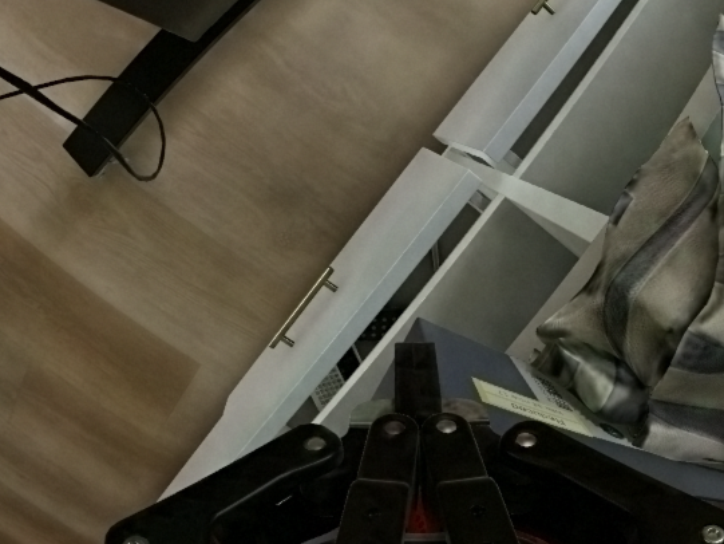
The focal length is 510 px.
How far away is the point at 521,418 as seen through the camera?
0.648ft

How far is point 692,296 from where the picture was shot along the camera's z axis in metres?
0.209

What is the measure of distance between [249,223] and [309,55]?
0.977 ft

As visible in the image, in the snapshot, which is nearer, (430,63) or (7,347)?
(430,63)

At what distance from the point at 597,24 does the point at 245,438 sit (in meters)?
0.600

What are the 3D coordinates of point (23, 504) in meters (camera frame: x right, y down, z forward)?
(-0.880, 0.638, 1.055)

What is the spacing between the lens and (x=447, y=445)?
111mm

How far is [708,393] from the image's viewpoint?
0.678 feet

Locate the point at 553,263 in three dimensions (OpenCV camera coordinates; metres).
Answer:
(0.189, -0.005, 0.484)

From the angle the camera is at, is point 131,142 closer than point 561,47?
No

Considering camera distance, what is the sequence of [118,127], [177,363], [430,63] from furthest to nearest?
[177,363] > [430,63] > [118,127]

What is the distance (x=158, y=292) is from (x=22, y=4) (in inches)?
23.38

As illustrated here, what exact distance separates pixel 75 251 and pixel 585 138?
859 millimetres

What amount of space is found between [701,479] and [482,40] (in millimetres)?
766

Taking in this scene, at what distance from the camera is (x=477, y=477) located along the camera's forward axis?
0.100m

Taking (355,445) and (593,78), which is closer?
(355,445)

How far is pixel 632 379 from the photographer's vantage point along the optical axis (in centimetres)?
22.6

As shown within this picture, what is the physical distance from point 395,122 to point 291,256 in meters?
0.290

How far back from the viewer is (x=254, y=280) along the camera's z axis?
2.926 feet

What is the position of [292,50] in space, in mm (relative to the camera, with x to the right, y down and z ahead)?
(-119, -354, 770)

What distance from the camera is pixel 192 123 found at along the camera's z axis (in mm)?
799

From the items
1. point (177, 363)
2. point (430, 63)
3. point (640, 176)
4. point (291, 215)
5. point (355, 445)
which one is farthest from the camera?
point (177, 363)

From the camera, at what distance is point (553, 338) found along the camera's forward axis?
251 millimetres
